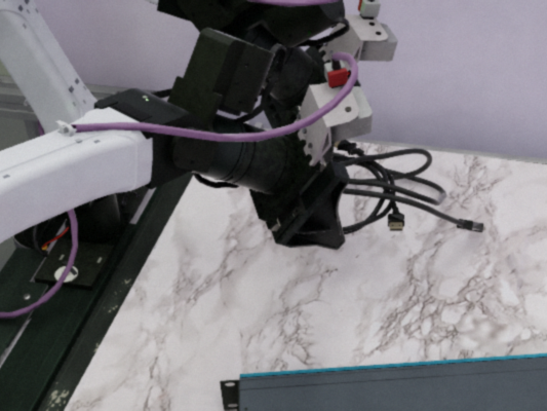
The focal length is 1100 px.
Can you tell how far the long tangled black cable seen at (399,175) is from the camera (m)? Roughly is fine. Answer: about 1.3 meters
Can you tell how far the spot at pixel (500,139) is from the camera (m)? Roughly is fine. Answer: about 1.4 meters
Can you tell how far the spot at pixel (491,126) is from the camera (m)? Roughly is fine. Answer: about 1.4 meters
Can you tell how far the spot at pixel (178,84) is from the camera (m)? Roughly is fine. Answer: about 1.0 meters
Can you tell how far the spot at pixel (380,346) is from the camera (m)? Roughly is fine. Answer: about 1.2 meters
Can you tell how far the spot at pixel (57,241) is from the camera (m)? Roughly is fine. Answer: about 1.3 meters
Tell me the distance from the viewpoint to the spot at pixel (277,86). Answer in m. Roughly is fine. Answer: about 1.1 meters
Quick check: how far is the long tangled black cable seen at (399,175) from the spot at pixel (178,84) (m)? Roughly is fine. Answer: about 0.4 meters
